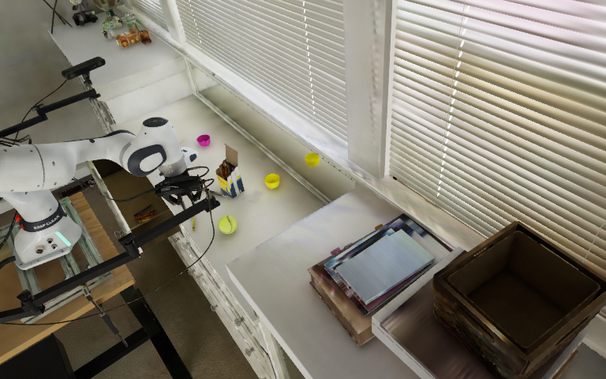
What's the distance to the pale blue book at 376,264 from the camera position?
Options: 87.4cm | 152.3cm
87.4cm
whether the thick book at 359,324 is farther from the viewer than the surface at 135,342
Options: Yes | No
No
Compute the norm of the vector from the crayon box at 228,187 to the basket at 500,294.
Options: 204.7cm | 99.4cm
99.4cm
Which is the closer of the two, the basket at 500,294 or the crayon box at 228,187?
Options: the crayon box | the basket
the basket
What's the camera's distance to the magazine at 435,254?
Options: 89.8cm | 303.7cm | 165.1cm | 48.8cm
89.8cm
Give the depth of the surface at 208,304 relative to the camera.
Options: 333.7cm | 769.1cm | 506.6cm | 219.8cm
219.8cm
